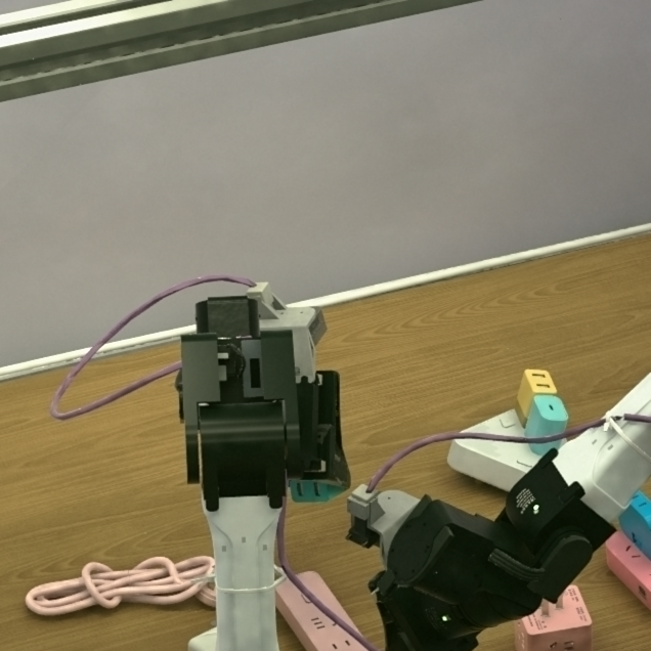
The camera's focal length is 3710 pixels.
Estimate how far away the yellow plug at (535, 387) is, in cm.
363.7
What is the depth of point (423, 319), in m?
3.79
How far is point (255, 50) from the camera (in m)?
3.65
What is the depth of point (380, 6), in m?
2.35
